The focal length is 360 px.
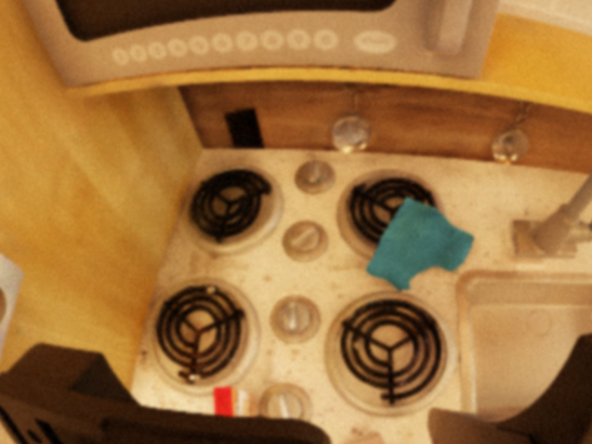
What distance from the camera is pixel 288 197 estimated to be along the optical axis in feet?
1.496

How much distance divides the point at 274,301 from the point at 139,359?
17.5 centimetres

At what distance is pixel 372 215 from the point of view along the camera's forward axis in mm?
404

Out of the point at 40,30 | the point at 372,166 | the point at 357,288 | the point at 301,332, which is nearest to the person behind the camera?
the point at 40,30

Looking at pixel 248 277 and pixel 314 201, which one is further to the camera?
pixel 314 201

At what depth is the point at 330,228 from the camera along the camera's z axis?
0.424 m

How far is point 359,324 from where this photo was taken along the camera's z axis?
0.338 metres

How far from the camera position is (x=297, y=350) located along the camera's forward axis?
0.352m

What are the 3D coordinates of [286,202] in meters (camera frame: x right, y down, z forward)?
(-0.012, -0.024, 0.452)

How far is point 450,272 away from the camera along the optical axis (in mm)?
372

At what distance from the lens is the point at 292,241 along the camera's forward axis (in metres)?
0.402

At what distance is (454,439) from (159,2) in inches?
10.62

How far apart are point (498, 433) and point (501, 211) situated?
40.3cm

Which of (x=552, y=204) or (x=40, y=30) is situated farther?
(x=552, y=204)

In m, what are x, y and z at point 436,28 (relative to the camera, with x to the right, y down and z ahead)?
(0.065, -0.097, 0.148)

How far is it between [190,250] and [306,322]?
17.6 cm

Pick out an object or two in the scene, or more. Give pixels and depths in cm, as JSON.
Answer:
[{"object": "stove knob", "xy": [297, 313], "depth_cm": 36.0}, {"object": "blue cloth", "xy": [408, 233], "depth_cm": 37.1}, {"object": "slotted skimmer", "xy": [363, 135], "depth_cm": 44.0}, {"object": "ladle", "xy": [516, 144], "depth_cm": 39.6}]

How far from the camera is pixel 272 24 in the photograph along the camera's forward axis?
0.609 ft
